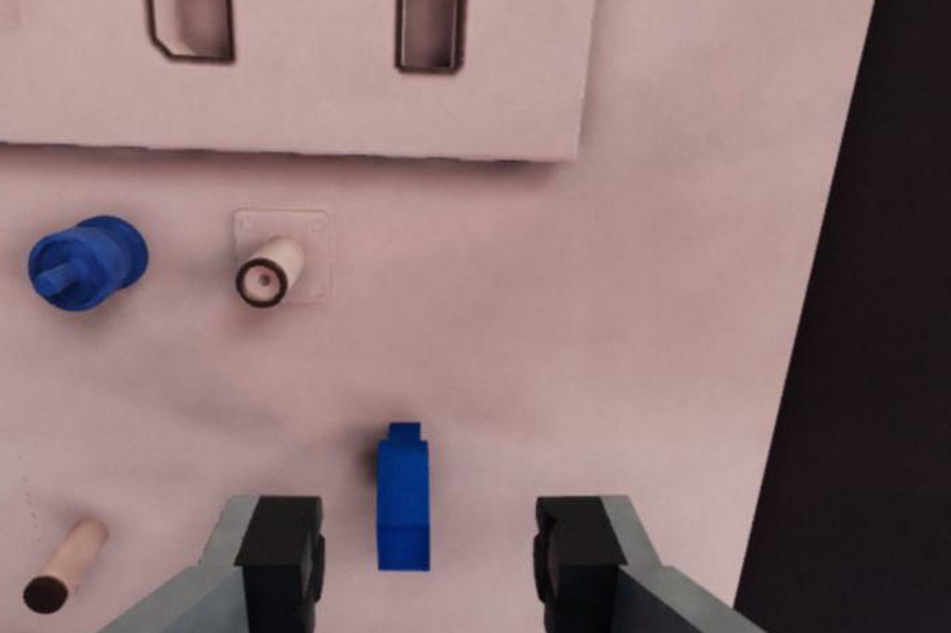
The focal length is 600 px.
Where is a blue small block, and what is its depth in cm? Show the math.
Pixel: (399, 448)
Opposite edges: (403, 422), (403, 571)
Apparent size = 571 − 422 = 149 px
Physical size ≈ 2.8 cm
Depth = focal length × physical size ÷ apparent size = 600 × 2.8 ÷ 149 = 11.3 cm
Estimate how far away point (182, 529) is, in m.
0.131
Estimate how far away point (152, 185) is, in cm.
11.0
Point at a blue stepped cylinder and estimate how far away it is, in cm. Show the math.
Pixel: (110, 247)
Opposite edges: (70, 227), (106, 298)
Apparent size = √((106 − 70)² + (298 − 227)²) = 80 px
Physical size ≈ 1.3 cm
Depth = focal length × physical size ÷ apparent size = 600 × 1.3 ÷ 80 = 9.8 cm
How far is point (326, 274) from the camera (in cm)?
11.3
